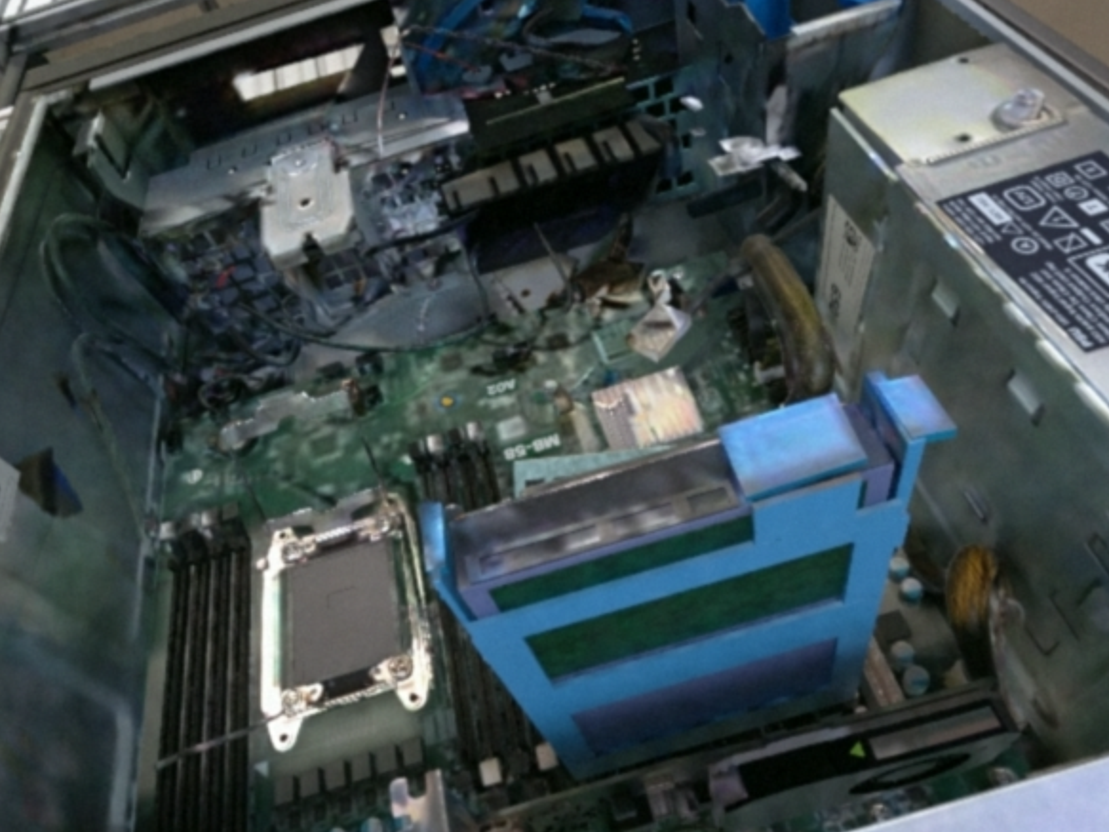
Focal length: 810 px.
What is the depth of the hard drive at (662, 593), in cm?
18.9
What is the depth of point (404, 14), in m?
0.429
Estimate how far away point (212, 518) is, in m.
0.392
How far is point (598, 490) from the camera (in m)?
0.183
